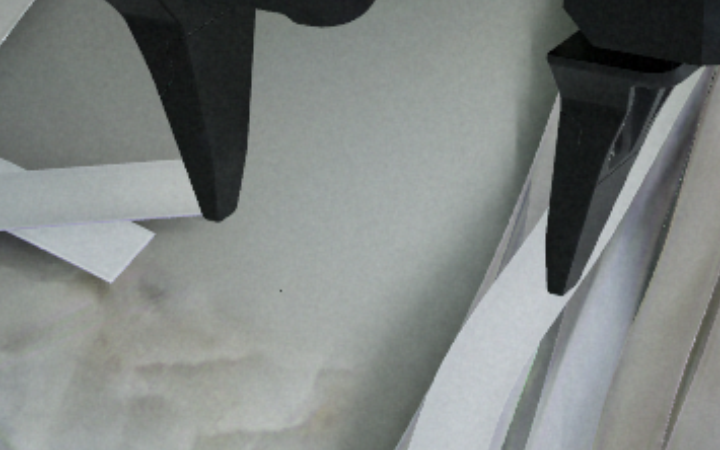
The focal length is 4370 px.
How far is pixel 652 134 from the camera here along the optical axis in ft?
3.71

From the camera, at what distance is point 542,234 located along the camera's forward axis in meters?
1.10

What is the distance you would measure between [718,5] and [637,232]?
174 millimetres

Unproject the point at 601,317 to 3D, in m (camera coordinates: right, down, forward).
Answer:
(0.061, 0.023, 1.098)

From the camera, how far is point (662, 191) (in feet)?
3.70

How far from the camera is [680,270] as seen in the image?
1096 mm

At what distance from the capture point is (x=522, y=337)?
1.08 meters

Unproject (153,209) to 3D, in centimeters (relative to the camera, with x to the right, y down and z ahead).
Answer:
(-5.3, -0.4, 111.8)

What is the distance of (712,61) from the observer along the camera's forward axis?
3.138 ft

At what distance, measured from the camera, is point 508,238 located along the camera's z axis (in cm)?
111.5

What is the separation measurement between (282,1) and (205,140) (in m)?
0.11

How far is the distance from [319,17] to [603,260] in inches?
7.49

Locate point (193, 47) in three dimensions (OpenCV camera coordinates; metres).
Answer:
(-0.039, -0.042, 1.036)

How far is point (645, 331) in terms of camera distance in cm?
108.2

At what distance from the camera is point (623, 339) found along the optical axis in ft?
3.59
